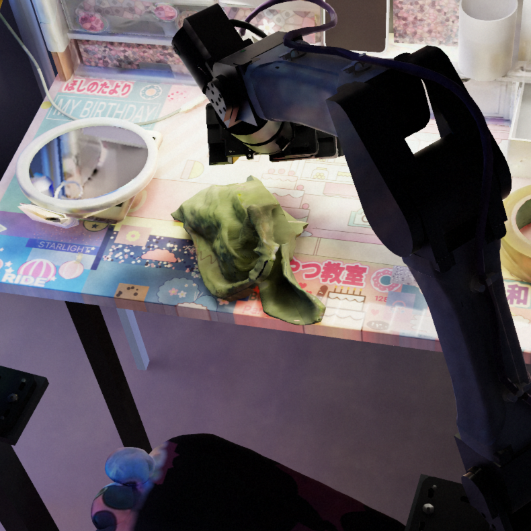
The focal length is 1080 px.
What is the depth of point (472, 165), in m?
0.763
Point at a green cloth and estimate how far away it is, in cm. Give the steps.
Position in the image: (261, 240)
Opposite edges: (203, 282), (295, 239)
Span in pixels = sqrt((295 - 203)^2 + (282 - 239)^2) = 102 px
Real span ≈ 11.4 cm
Distance from the camera = focal length * real span / span in pixels = 1080 * 11.4 / 102 = 120.7 cm
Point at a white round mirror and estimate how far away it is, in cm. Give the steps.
Position in the image: (57, 162)
Opposite edges: (25, 196), (149, 133)
Span in pixels = sqrt((149 - 25)^2 + (196 - 133)^2) = 139 px
Real span ≈ 17.5 cm
Distance from the camera = focal length * real span / span in pixels = 1080 * 17.5 / 139 = 136.0 cm
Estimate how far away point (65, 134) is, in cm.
134.6
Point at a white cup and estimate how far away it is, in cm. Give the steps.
Position in the image: (497, 37)
Opposite edges: (458, 39), (514, 41)
Span in pixels = sqrt((514 - 458)^2 + (41 - 39)^2) = 56 px
Real span ≈ 6.2 cm
Distance from the camera = focal length * real span / span in pixels = 1080 * 6.2 / 56 = 119.6 cm
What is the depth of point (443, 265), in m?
0.772
